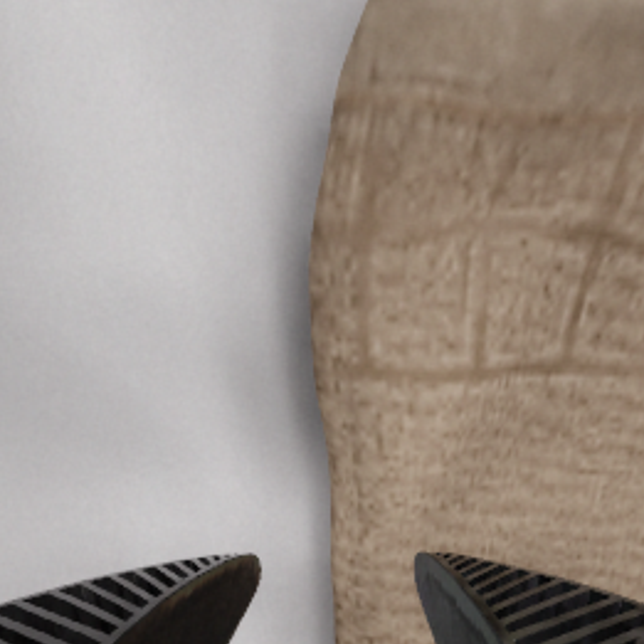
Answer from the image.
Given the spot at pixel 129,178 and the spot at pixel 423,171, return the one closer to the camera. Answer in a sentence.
Of the spot at pixel 423,171 and the spot at pixel 129,178, the one nearer the lens is the spot at pixel 423,171.
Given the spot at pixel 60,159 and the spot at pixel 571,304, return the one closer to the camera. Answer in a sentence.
Of the spot at pixel 571,304 and the spot at pixel 60,159, the one nearer the lens is the spot at pixel 571,304.
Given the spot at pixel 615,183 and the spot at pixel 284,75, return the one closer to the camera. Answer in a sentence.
Of the spot at pixel 284,75 and the spot at pixel 615,183, the one nearer the lens is the spot at pixel 615,183.
